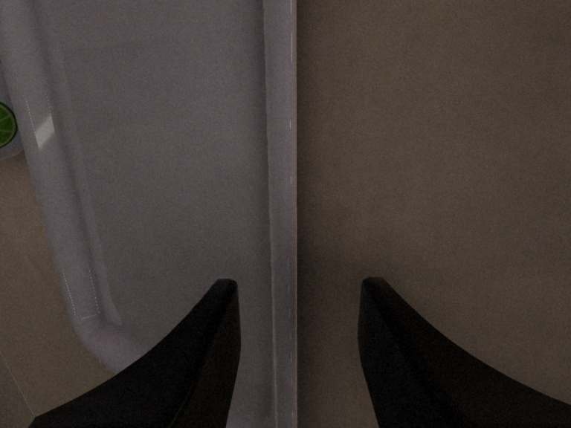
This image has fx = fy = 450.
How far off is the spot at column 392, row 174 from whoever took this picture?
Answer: 13.0 cm.
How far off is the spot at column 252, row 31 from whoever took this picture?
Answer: 14.1 cm.
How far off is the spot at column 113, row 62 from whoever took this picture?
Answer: 19.5 cm.
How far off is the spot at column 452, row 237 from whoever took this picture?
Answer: 12.5 cm.
